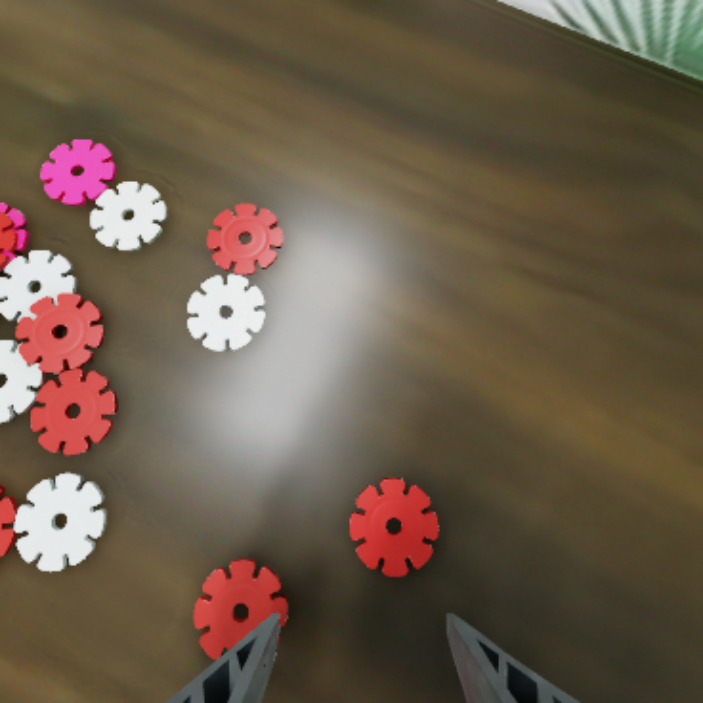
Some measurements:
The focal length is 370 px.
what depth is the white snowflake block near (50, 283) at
149 mm
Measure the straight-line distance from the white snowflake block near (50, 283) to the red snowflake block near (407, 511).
169 mm
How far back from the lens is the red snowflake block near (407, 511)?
146 mm
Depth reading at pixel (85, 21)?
163 mm
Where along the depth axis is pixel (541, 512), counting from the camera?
150 mm
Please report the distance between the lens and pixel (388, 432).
151 mm
